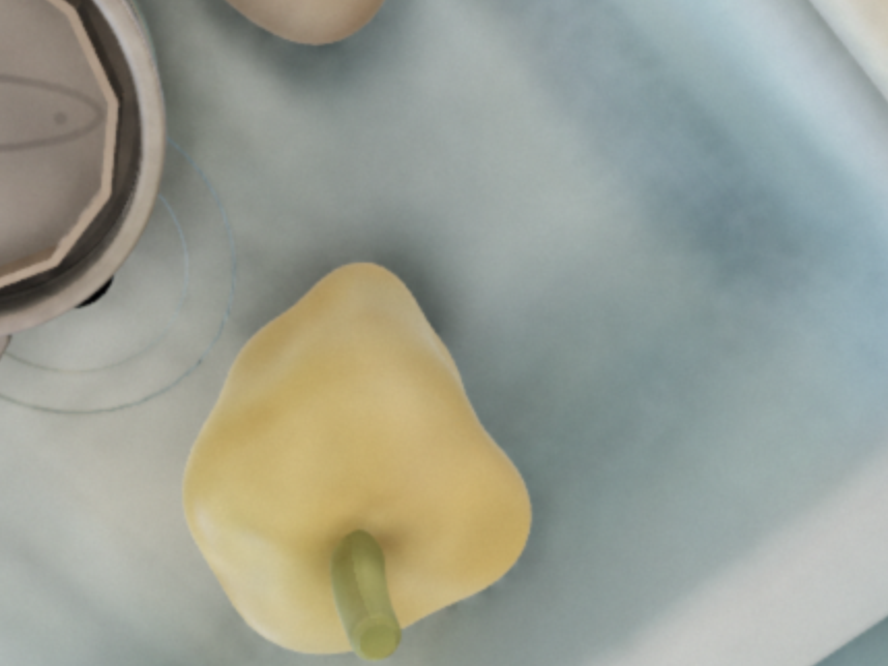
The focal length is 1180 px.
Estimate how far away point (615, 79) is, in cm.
18.9
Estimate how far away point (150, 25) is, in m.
0.191
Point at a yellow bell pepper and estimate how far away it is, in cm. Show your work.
Location: (303, 439)
Opposite edges: (207, 562), (465, 396)
Span in the image = √((465 − 207)² + (562 − 396)²) = 307 px
Physical span ≈ 4.3 cm
Distance from the camera = focal length × physical span ÷ span in the image = 1180 × 4.3 ÷ 307 = 16.5 cm
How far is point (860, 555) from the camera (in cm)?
16.9
